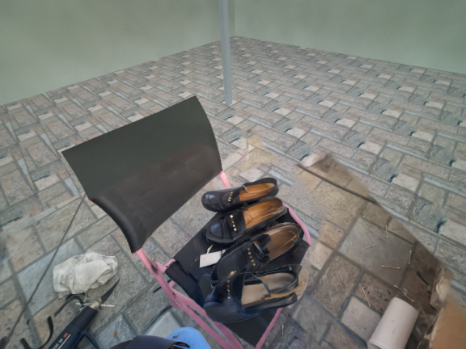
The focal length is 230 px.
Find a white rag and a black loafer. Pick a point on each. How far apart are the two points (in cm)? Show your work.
White rag: at (93, 266), depth ≈ 99.5 cm
Black loafer: at (246, 191), depth ≈ 85.1 cm
Gap across the image ≈ 74.7 cm
Depth gap = 99.5 - 85.1 = 14.4 cm
Straight-line distance = √(gap across the image² + depth gap²) = √(74.7² + 14.4²) = 76.1 cm
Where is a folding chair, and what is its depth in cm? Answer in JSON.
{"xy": [150, 166], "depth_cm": 64.3}
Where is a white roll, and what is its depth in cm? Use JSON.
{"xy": [403, 315], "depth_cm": 81.2}
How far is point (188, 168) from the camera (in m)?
0.750
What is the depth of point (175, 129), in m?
0.676
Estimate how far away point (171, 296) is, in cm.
74.9
